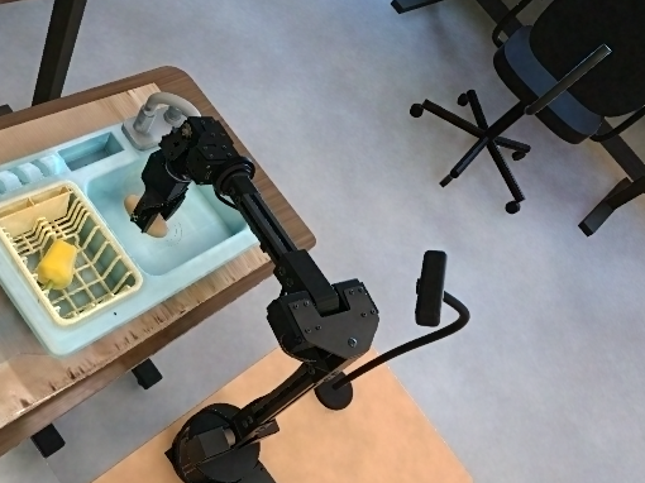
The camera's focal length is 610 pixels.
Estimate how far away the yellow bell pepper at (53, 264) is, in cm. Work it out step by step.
Real span ≈ 4.4 cm
Edges: (43, 258), (73, 277)
Apparent span = √((73 - 43)² + (277 - 258)²) = 36 px
Distance from the camera = focal length · real span / apparent span = 610 · 4.4 / 36 = 74.6 cm
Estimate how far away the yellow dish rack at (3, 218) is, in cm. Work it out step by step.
Real span ≈ 18.3 cm
Edges: (27, 192), (104, 308)
Apparent span = √((104 - 27)² + (308 - 192)²) = 139 px
Distance from the camera = focal length · real span / apparent span = 610 · 18.3 / 139 = 80.3 cm
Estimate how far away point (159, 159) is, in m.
0.733
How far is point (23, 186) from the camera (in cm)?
79.3
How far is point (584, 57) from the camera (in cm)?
202.5
